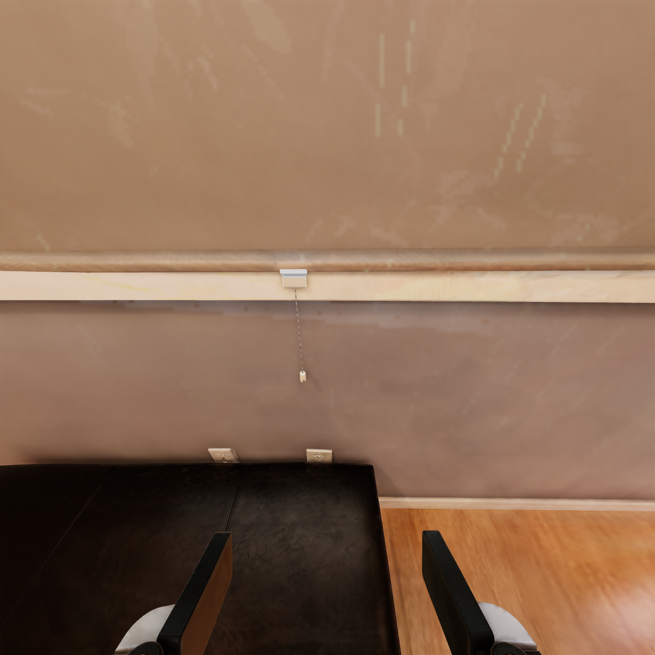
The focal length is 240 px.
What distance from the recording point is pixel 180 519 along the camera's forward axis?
0.611 metres

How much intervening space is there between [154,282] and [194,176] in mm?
186

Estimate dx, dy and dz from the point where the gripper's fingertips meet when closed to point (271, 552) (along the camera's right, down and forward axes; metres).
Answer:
(-0.132, 0.428, 0.440)

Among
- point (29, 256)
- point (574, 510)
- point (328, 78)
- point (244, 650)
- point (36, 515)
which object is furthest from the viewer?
point (574, 510)

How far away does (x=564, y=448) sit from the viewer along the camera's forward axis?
72.2 centimetres

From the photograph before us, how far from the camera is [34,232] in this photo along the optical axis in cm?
35.3

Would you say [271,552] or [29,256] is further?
[271,552]

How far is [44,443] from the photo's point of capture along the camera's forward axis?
73.8 centimetres

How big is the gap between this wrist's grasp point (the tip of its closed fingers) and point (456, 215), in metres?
0.375

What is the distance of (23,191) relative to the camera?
32.3 cm

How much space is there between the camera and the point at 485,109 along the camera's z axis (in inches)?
10.56

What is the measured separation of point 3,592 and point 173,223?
87.1 centimetres

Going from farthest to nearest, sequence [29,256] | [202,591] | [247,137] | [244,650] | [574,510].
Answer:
1. [574,510]
2. [244,650]
3. [29,256]
4. [247,137]
5. [202,591]

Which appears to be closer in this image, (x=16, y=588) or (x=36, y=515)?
(x=16, y=588)

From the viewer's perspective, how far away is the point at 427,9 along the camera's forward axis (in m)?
0.231

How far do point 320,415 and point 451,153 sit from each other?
0.590 meters

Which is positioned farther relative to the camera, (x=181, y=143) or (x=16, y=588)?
(x=16, y=588)

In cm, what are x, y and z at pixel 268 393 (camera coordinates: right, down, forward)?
(-14.5, 16.3, 58.6)

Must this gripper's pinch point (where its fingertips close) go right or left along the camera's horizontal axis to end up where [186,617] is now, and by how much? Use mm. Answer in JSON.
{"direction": "left", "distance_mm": 44}

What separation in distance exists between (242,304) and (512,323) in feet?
1.675

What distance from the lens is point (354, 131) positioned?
0.281m

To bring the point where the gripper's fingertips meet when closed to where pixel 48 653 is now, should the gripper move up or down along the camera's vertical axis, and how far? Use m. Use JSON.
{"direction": "down", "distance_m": 0.514}

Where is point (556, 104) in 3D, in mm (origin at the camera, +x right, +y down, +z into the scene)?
(255, -248, 265)

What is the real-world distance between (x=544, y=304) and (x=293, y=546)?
0.749 metres

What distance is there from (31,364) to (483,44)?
0.948 metres

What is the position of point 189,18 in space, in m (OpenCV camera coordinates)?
(-0.137, -0.306, 0.236)

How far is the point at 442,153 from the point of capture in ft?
0.954
